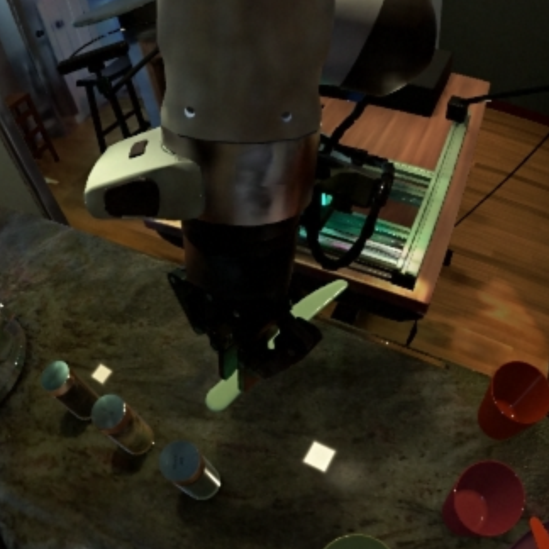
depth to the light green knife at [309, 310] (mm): 388
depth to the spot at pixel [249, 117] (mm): 182
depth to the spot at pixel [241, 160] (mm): 193
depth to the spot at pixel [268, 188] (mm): 207
